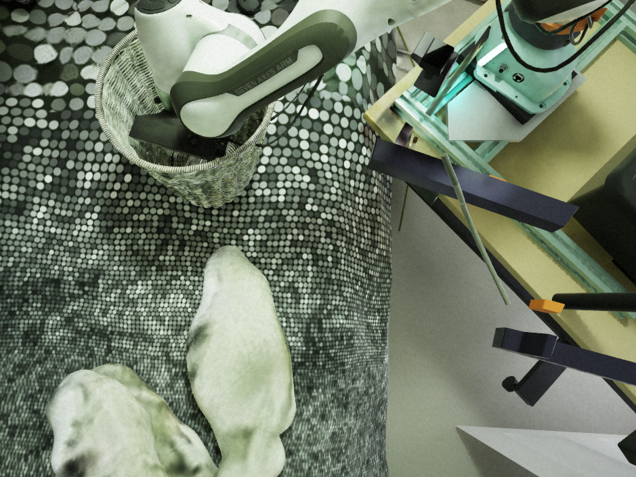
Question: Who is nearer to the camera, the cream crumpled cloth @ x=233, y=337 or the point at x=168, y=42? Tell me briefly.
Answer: The point at x=168, y=42.

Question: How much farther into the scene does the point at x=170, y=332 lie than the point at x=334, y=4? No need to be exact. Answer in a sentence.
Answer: That's about 40 centimeters.

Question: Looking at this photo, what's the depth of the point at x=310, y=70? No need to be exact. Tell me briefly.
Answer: About 44 centimeters.

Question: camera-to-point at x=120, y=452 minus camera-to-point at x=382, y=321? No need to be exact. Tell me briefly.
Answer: About -43 centimeters.

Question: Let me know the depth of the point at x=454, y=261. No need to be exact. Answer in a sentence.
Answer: I'd say 174 centimeters.

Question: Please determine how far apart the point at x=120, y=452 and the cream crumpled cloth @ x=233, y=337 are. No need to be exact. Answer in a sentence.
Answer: That's roughly 25 centimeters.

